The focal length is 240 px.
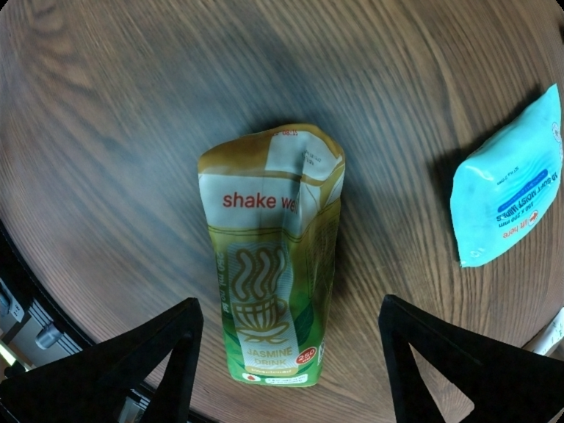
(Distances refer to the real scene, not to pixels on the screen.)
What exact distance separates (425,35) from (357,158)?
0.252ft

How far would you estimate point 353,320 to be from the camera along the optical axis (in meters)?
0.147

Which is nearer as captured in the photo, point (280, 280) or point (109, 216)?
point (280, 280)

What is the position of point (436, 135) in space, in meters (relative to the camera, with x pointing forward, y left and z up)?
(0.100, -0.079, 0.039)

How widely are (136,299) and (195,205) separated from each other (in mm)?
95

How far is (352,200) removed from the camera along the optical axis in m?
0.114

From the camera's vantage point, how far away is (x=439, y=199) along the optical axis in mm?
113

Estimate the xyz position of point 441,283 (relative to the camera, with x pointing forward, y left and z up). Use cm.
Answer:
(13.6, -11.2, -5.0)

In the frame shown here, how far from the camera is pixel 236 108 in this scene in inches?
3.87

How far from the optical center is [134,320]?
6.04 inches

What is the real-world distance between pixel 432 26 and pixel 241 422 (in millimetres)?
439

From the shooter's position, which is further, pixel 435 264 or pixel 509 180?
pixel 435 264

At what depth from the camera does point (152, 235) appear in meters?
0.123

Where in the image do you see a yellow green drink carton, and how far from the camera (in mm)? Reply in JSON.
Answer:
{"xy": [291, 262], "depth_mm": 78}

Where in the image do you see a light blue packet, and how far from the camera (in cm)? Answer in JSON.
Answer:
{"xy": [523, 183], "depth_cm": 8.3}

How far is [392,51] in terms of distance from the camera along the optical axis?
8.6 cm

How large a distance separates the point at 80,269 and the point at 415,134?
242 mm

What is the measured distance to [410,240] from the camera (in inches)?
4.84

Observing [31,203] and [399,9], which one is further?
[31,203]
